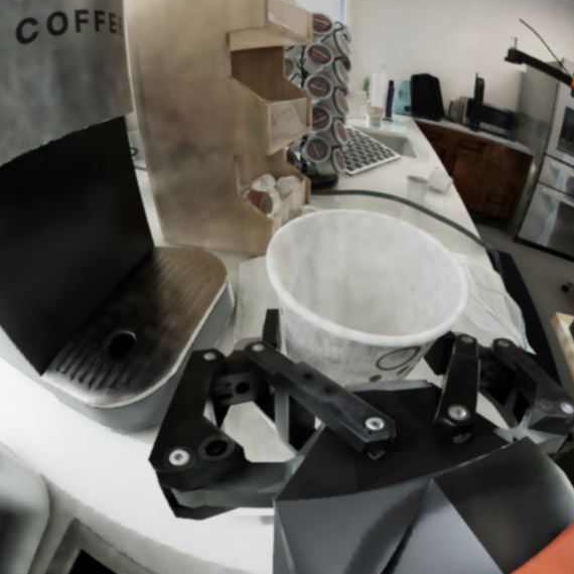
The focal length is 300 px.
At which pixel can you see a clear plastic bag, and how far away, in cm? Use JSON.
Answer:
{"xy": [487, 300], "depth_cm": 17.4}

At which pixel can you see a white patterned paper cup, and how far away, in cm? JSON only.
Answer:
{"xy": [348, 321], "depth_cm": 19.4}

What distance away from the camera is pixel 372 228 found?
0.15 metres

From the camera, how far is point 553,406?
0.07 meters

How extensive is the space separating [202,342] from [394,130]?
1441 mm

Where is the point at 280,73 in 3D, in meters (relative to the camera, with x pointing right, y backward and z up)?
(-0.010, -0.352, 0.311)

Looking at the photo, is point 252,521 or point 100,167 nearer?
point 252,521

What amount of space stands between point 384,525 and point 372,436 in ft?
0.09

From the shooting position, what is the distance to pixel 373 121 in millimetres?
1237

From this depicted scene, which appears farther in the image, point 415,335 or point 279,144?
point 279,144

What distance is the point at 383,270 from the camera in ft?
0.54

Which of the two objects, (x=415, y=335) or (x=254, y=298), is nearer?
(x=415, y=335)

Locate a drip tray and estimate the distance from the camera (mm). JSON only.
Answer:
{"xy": [112, 419], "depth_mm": 177}

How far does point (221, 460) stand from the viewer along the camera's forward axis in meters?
0.06

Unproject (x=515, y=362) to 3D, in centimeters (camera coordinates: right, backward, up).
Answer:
(9.5, -9.5, -3.0)

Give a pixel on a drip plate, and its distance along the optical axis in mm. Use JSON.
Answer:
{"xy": [150, 321], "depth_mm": 231}

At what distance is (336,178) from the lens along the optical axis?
56.2 centimetres

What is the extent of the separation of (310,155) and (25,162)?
1.434 feet

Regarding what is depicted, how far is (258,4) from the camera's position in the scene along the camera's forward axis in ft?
0.60

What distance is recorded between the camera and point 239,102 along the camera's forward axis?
25.4 cm

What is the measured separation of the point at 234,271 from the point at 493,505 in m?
0.34
